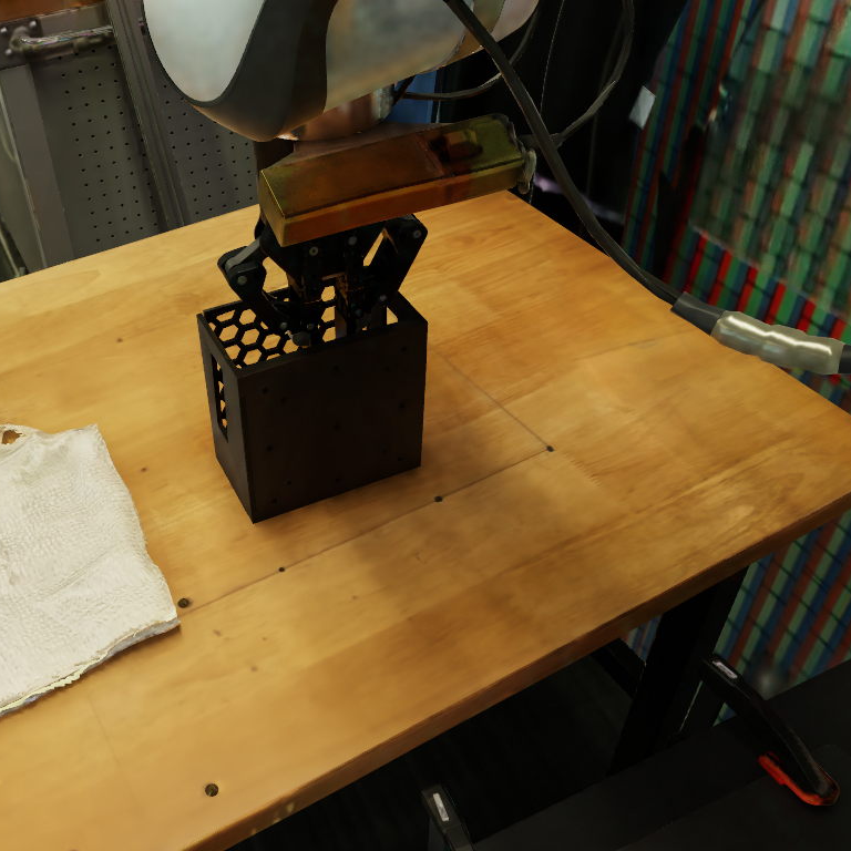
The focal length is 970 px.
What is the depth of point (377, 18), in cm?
36.6
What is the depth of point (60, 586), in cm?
63.8
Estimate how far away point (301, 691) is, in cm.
58.6
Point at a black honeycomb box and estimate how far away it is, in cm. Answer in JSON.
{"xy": [311, 409], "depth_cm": 64.1}
